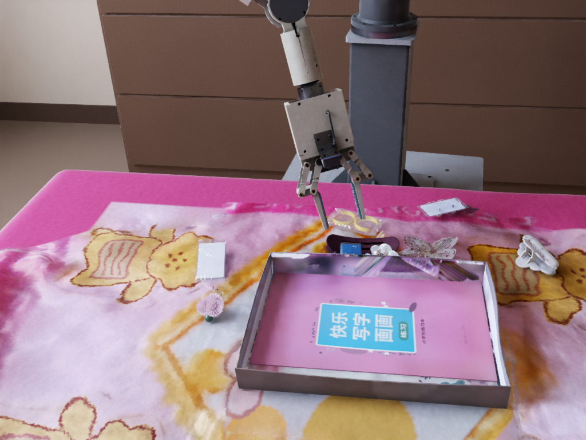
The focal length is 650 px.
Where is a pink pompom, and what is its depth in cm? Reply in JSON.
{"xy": [205, 307], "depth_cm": 86.8}
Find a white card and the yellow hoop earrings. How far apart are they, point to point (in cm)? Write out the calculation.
White card: pixel (213, 270), depth ≈ 96.6 cm
Yellow hoop earrings: pixel (337, 219), depth ≈ 107.4 cm
Gap across the image ≈ 20.7 cm
Depth gap = 107.4 - 96.6 = 10.8 cm
Straight-line distance = √(gap across the image² + depth gap²) = √(20.7² + 10.8²) = 23.3 cm
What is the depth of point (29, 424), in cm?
74.7
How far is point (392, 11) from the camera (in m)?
1.26
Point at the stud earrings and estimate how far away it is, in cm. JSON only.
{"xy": [450, 205], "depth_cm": 109.1}
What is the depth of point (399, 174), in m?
1.44
